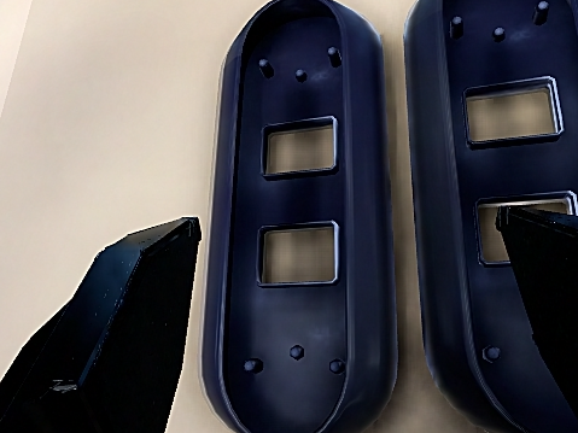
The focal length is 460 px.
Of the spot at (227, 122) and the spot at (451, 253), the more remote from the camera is the spot at (227, 122).
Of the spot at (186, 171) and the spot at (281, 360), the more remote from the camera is the spot at (186, 171).
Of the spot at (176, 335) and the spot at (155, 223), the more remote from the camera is the spot at (155, 223).
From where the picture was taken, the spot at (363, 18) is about 6.3 in away.
